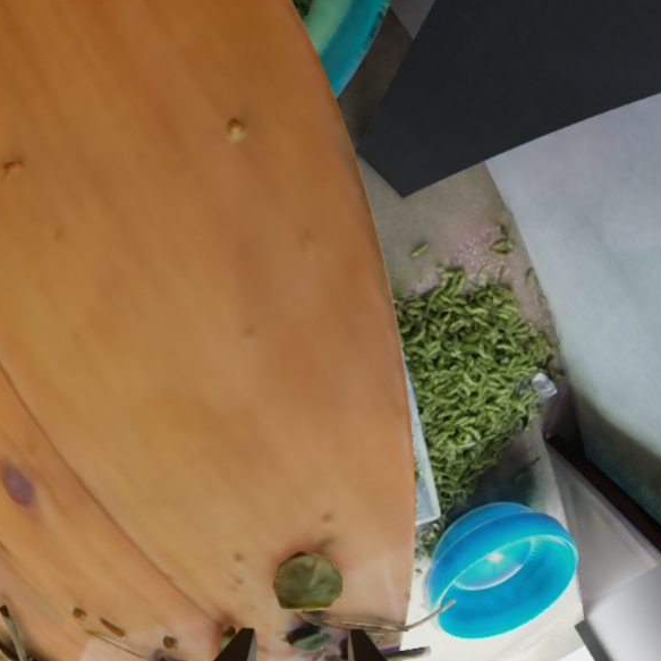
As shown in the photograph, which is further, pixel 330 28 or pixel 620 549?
pixel 620 549

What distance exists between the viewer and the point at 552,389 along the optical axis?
906 millimetres

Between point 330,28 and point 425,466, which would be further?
point 425,466

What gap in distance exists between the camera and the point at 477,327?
87.6cm

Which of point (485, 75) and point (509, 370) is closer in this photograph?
point (485, 75)

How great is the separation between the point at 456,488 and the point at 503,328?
424 millimetres

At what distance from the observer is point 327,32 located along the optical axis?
149 millimetres

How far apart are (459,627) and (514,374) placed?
29.38 inches

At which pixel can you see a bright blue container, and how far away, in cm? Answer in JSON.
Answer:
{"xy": [493, 565], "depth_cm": 93.1}

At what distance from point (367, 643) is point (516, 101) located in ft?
1.20

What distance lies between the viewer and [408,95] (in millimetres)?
416

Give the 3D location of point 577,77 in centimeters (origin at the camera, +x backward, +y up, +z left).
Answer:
(-19.8, 16.9, -16.5)

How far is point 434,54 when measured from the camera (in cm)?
30.6

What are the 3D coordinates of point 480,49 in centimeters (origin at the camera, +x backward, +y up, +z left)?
(-25.3, 22.3, -12.0)

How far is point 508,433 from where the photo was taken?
3.082ft

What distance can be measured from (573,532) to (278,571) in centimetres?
129.4

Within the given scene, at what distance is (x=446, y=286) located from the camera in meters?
0.86

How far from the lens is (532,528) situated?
79.2 centimetres
